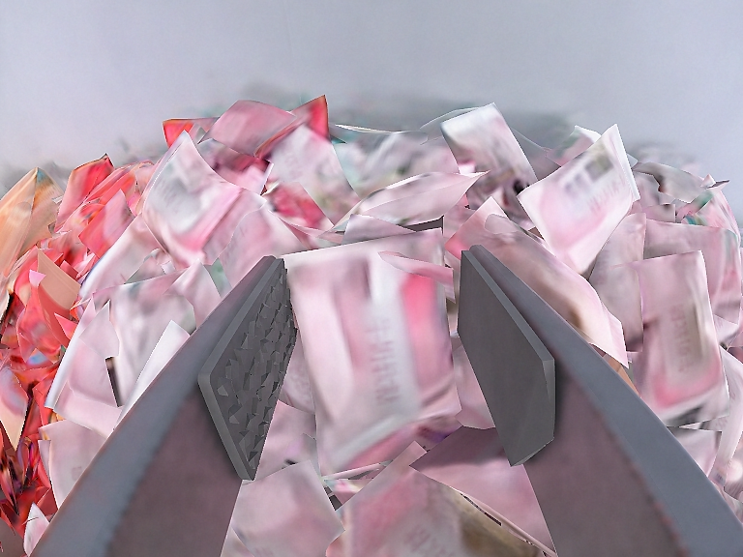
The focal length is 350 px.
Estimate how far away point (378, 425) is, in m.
0.091
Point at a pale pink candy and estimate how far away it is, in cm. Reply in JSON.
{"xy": [371, 358], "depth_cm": 8.8}
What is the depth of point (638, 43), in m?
0.123
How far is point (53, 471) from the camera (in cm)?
8.3
